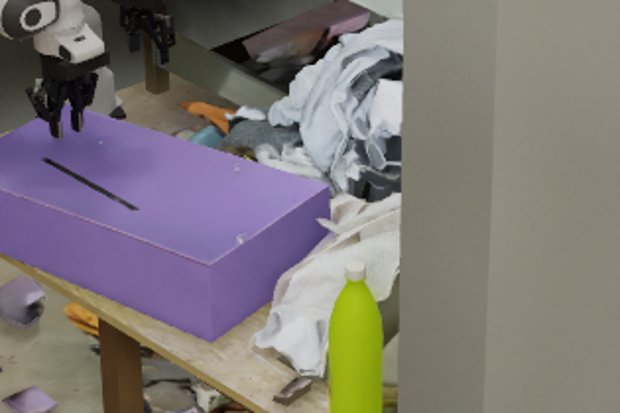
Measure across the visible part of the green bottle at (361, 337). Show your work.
Physical size ≈ 8.3 cm
Edge pixels: (329, 337), (383, 337)
Size in pixels = 383 - 329 = 54 px
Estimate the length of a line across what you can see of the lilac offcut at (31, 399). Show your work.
Physical size ≈ 10.7 cm
Edge pixels: (3, 399), (50, 399)
Size in pixels = 50 - 3 = 47 px
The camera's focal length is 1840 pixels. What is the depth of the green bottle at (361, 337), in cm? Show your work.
Depth = focal length * physical size / size in pixels = 1840 * 8.3 / 54 = 282.8 cm
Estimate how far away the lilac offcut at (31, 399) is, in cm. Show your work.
Depth = focal length * physical size / size in pixels = 1840 * 10.7 / 47 = 418.9 cm
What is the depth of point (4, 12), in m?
2.997
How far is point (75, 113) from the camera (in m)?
3.216
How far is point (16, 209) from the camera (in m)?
3.289
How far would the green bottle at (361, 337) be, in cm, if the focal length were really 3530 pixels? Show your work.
Depth = focal length * physical size / size in pixels = 3530 * 8.3 / 54 = 542.6 cm
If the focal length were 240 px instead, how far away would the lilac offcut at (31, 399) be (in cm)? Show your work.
Depth = focal length * physical size / size in pixels = 240 * 10.7 / 47 = 54.6 cm
